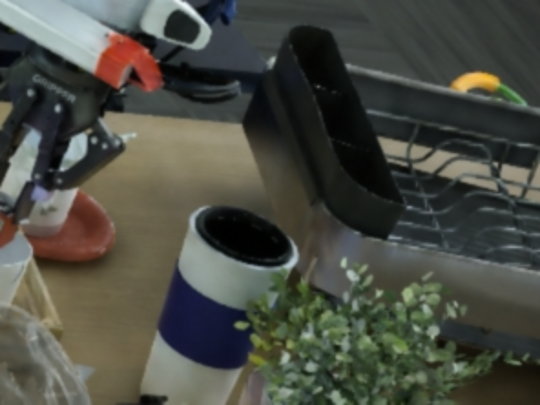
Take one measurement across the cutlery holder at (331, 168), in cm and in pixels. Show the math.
True size ≈ 7.6 cm
Edges: (290, 154), (370, 119)
Size in the image = sqrt((370 - 290)^2 + (154 - 119)^2) = 87 px
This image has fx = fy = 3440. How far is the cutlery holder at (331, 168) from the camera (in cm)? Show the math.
Distance from the camera = focal length * true size / size in the image = 3440 * 7.6 / 87 = 300.5 cm
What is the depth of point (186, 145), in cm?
316.1
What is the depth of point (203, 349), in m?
2.684
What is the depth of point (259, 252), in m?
2.719
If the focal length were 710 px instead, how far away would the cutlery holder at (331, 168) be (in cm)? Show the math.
Distance from the camera = focal length * true size / size in the image = 710 * 7.6 / 87 = 62.0 cm
